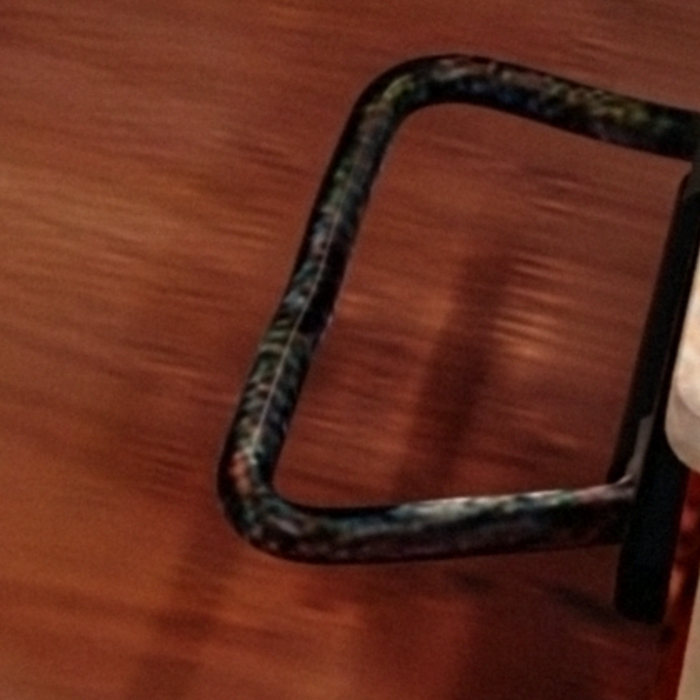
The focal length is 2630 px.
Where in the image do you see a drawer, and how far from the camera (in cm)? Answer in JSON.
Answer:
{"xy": [657, 512], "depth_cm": 33.4}

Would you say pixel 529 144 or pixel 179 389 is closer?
pixel 179 389

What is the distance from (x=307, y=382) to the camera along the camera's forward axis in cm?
41.9

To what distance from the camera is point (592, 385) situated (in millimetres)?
420

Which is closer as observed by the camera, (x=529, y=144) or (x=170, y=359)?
(x=170, y=359)

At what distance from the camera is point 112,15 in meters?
0.482

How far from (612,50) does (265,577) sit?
13.8 centimetres

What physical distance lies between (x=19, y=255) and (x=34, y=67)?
4.9 centimetres

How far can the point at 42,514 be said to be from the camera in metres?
0.398

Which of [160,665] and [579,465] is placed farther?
[579,465]

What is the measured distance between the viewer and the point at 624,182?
454 mm

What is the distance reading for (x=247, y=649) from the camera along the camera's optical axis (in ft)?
1.251

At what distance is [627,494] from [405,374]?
87mm

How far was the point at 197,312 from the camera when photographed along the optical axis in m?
0.429

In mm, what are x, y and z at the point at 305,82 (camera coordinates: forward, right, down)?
(470, -8, -48)

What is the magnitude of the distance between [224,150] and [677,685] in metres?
0.161

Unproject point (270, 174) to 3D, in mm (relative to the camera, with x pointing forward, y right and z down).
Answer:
(453, -14, -30)

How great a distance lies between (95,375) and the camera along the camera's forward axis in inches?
16.47
